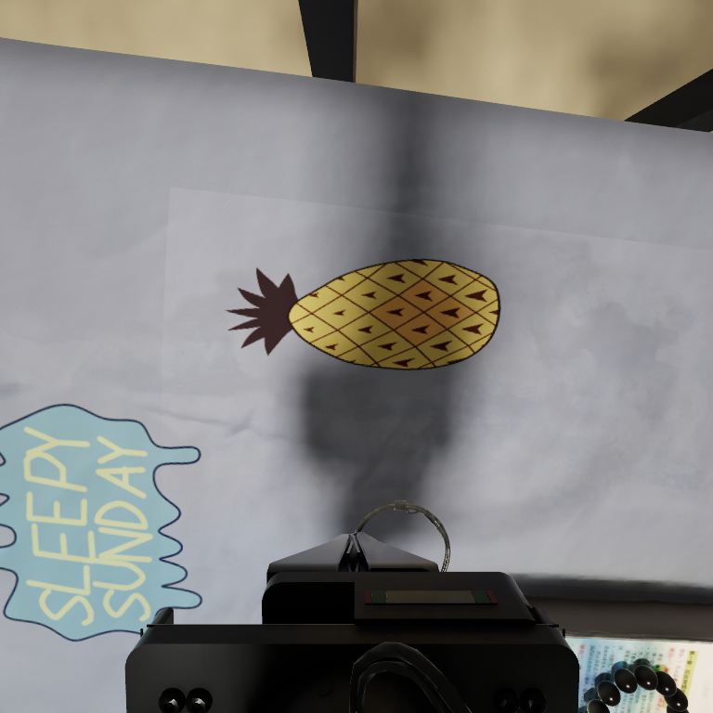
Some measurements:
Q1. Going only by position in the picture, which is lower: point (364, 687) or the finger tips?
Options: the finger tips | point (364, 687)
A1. point (364, 687)

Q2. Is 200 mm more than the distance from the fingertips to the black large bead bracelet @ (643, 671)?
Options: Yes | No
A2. No

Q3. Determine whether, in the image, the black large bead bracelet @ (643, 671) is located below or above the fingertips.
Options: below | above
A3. below

